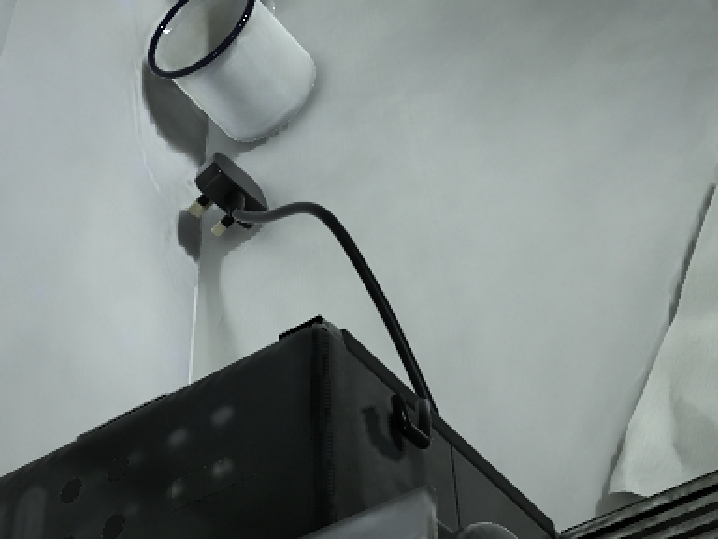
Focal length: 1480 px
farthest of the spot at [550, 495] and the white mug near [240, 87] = the white mug near [240, 87]
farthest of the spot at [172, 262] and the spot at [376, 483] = the spot at [172, 262]
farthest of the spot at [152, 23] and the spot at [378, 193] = the spot at [152, 23]
